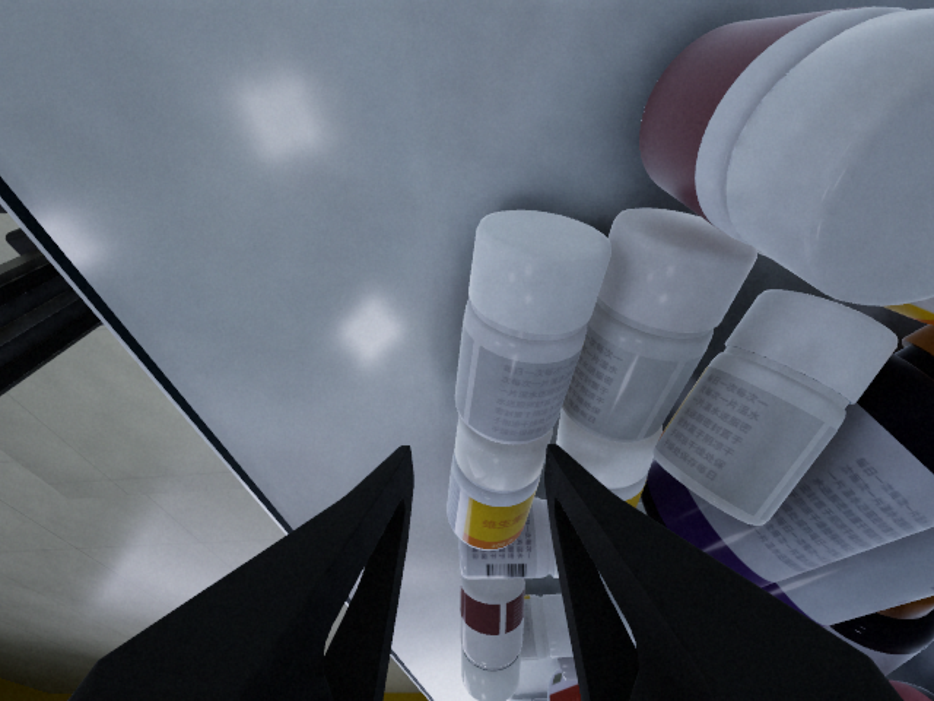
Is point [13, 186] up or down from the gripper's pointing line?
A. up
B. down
A

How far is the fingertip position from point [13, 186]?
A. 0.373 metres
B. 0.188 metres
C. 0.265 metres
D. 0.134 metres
D

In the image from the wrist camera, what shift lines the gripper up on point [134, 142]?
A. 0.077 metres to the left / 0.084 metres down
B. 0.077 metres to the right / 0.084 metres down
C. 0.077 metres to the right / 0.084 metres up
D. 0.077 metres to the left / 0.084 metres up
D

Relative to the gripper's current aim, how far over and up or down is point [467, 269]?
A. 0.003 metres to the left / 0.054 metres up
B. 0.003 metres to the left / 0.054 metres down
A

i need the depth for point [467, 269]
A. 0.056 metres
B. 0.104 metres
B

